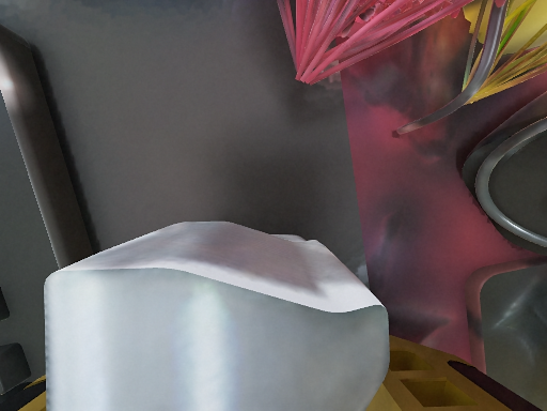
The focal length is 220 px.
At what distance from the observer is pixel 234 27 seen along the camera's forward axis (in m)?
0.107

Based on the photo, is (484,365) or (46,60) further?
(484,365)

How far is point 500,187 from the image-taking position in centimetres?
11.0

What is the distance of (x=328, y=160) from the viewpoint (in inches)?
4.54

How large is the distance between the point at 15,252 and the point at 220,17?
0.456 feet

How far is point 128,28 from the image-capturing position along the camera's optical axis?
105 mm

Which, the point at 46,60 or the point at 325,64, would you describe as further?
the point at 46,60

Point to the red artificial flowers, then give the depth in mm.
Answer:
(366, 13), 64 mm

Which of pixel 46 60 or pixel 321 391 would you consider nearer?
pixel 321 391

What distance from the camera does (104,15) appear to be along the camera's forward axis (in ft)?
0.340

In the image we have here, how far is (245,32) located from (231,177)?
2.79 inches

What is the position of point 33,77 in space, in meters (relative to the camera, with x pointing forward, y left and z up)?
(0.097, 0.107, 0.057)

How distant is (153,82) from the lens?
107 millimetres

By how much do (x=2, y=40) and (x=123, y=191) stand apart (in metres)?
0.071

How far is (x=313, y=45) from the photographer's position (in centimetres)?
6.3

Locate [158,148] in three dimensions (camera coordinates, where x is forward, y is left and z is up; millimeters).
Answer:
(111, 58, 29)

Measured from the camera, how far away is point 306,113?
0.113m
